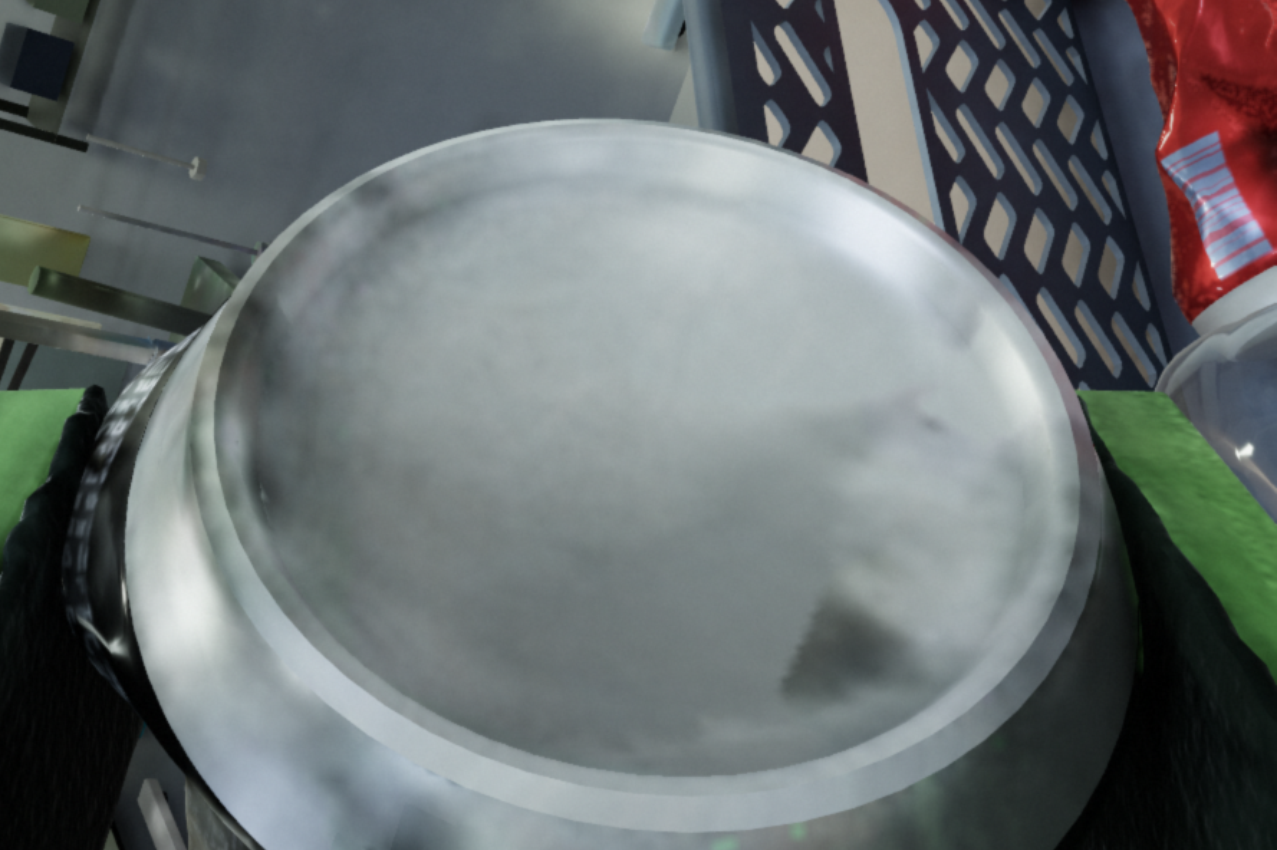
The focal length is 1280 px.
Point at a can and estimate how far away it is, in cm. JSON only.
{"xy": [779, 481], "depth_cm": 6.6}
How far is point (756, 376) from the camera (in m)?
0.070
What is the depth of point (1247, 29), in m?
0.217
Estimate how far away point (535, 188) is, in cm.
7.6
